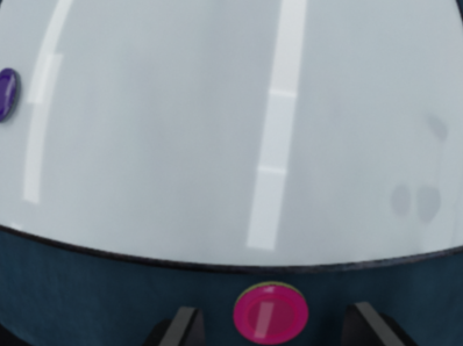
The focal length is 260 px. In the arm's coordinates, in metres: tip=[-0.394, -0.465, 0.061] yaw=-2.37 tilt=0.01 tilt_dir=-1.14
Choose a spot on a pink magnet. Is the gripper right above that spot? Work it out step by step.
Pink magnet: pixel (278, 309)
Where the gripper would land: (272, 313)
Error right in the image ~ 0.003 m
Error up in the image ~ 0.001 m
Image right, in the arm's axes = (cos(yaw), sin(yaw)) = (cos(-2.37), sin(-2.37)) = (-0.717, -0.697)
Image up, in the arm's axes = (-sin(yaw), cos(yaw)) = (0.697, -0.717)
Move = error right * image right + error up * image up = 0.003 * (-0.717, -0.697) + 0.001 * (0.697, -0.717) = (-0.001, -0.003) m
Target = tip + move = (-0.394, -0.465) + (-0.001, -0.003) = (-0.395, -0.468) m
Distance to move = sqrt((-0.001)**2 + (-0.003)**2) = 0.003 m
Lined up (within 0.02 m)? 0.003 < 0.02, so yes
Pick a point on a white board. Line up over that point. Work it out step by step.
White board: pixel (315, 117)
Where the gripper would land: (272, 313)
Error right in the image ~ 0.017 m
Error up in the image ~ 0.076 m
Image right, in the arm's axes = (cos(yaw), sin(yaw)) = (cos(-2.37), sin(-2.37)) = (-0.717, -0.697)
Image up, in the arm's axes = (-sin(yaw), cos(yaw)) = (0.697, -0.717)
Move = error right * image right + error up * image up = 0.017 * (-0.717, -0.697) + 0.076 * (0.697, -0.717) = (0.041, -0.066) m
Target = tip + move = (-0.394, -0.465) + (0.041, -0.066) = (-0.353, -0.531) m
Distance to move = sqrt(0.041**2 + (-0.066)**2) = 0.078 m
Lined up before the move (within 0.02 m)? 0.078 >= 0.02, so no
